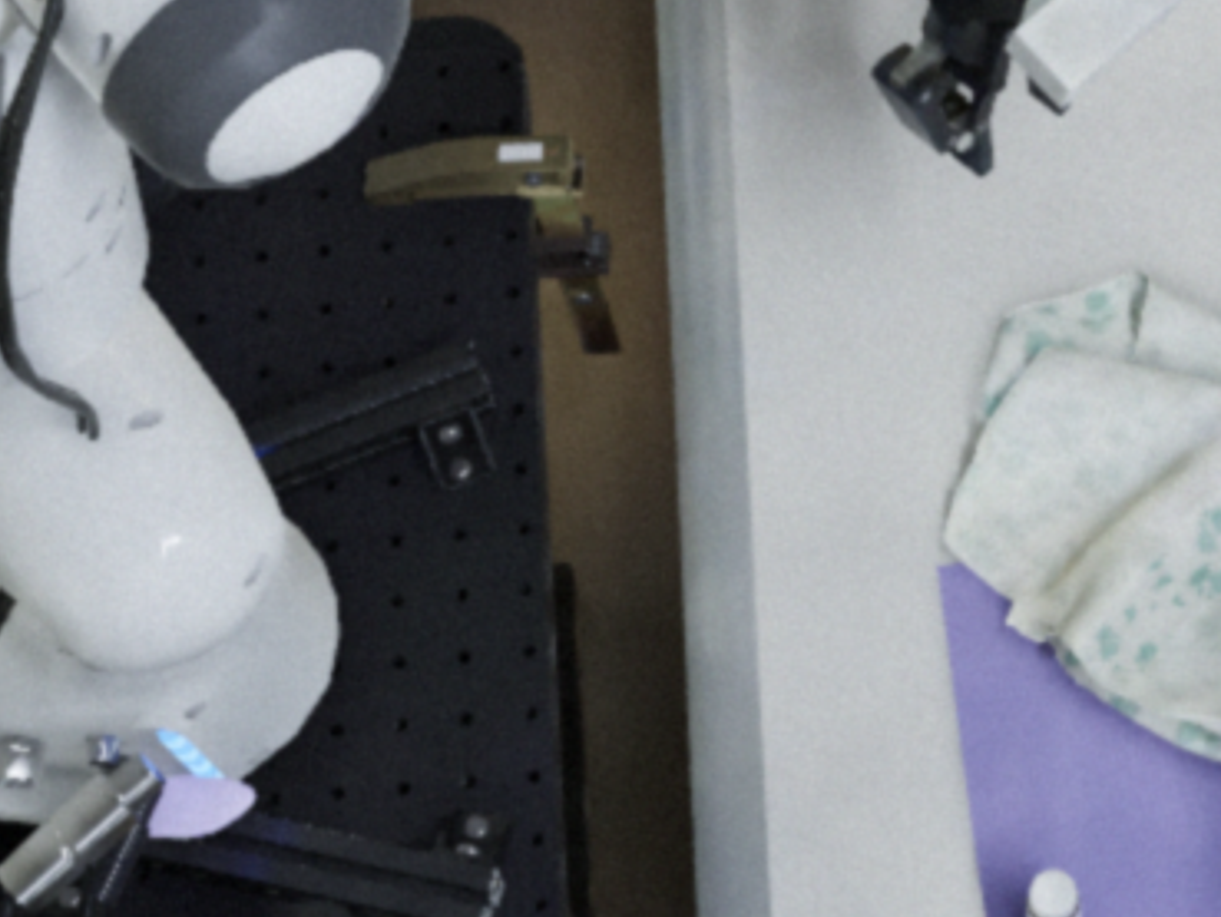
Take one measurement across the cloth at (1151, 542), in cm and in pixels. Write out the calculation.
True span ~ 19.9 cm
Edges: (1113, 708), (1206, 311)
Apparent span = sqrt((1206 - 1113)**2 + (708 - 311)**2) = 408 px
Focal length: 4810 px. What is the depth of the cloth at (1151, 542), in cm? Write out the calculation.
Distance from the camera = focal length * true span / apparent span = 4810 * 19.9 / 408 = 234.6 cm
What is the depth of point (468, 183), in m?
2.319
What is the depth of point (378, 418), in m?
2.251
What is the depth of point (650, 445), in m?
3.067
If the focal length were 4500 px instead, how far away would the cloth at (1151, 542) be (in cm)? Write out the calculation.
Distance from the camera = focal length * true span / apparent span = 4500 * 19.9 / 408 = 219.5 cm
